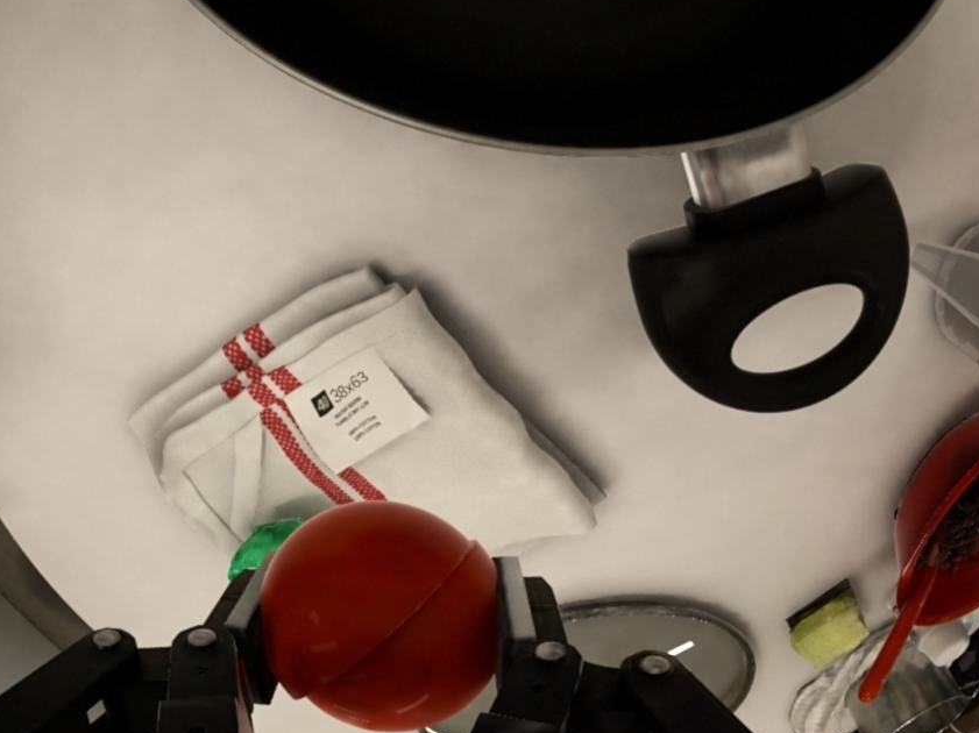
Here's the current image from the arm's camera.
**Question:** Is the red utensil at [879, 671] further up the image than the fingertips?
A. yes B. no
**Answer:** B

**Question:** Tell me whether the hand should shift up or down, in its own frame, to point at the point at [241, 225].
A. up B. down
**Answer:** A

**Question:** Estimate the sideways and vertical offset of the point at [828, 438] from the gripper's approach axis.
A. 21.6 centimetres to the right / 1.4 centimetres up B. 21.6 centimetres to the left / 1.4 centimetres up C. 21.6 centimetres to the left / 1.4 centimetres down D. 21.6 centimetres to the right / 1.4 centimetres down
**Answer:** D

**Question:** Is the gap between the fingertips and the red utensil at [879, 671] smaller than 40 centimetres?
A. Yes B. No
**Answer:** A

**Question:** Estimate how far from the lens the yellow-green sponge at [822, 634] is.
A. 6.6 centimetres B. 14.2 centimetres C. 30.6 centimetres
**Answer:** C

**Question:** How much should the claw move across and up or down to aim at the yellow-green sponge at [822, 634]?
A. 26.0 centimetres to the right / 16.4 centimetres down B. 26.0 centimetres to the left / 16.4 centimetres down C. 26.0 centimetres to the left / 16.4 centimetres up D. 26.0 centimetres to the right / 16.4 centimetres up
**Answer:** A

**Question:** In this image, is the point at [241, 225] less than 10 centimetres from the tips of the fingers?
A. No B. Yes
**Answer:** A

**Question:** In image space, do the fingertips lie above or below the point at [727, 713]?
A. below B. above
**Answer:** B

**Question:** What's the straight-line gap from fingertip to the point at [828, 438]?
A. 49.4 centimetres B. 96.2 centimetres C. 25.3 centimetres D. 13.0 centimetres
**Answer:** C

